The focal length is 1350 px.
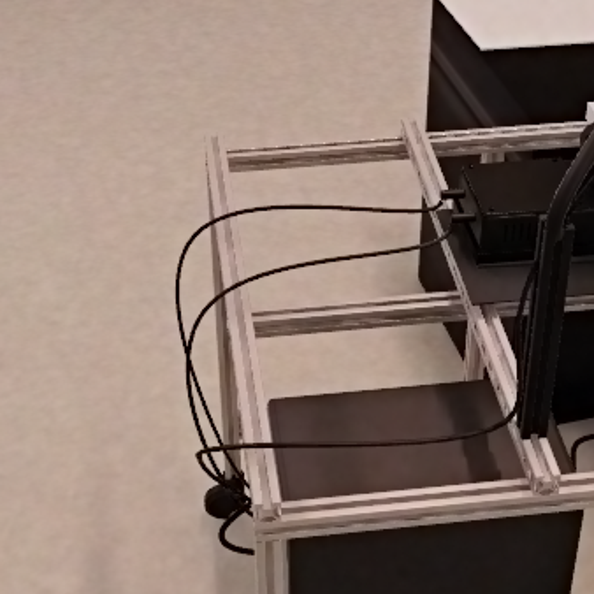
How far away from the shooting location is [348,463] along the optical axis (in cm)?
114.7

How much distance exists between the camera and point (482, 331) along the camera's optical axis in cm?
114.0

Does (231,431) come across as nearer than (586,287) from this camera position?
No

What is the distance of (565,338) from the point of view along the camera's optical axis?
177.6 centimetres

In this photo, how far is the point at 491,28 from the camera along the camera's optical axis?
5.765ft

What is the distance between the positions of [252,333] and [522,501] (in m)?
0.27

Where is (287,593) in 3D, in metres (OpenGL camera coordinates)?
(-0.008, -0.254, -1.156)

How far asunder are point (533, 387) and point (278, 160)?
0.51 metres

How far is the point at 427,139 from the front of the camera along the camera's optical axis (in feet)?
4.57

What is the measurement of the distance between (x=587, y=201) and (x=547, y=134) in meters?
0.27

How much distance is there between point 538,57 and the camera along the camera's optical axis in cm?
170.1

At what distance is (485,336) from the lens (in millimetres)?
1135

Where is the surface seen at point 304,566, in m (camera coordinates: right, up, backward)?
(0.007, -0.224, -1.120)

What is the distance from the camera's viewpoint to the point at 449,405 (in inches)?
47.39

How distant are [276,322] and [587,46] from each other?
29.27 inches

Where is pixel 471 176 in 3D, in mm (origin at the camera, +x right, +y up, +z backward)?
(158, 109, -1215)

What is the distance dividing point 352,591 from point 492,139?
53.4 centimetres

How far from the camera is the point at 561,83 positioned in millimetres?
1645

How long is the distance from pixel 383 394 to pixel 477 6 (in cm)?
78.3
